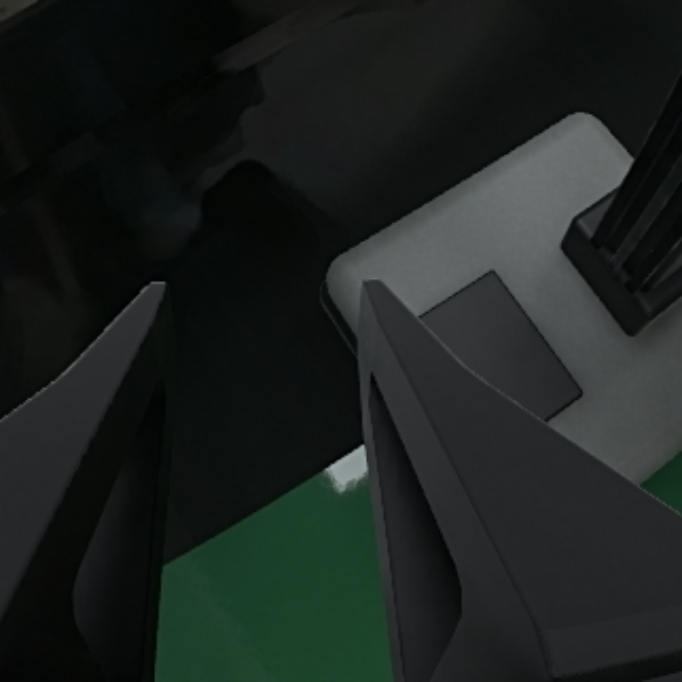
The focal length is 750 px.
- the surface at (447, 316) depth from viewpoint: 925 millimeters
- the surface at (81, 428) depth from viewpoint: 70 millimeters
- the surface at (566, 462) depth from viewpoint: 66 millimeters
- the surface at (515, 225) depth from viewpoint: 960 millimeters
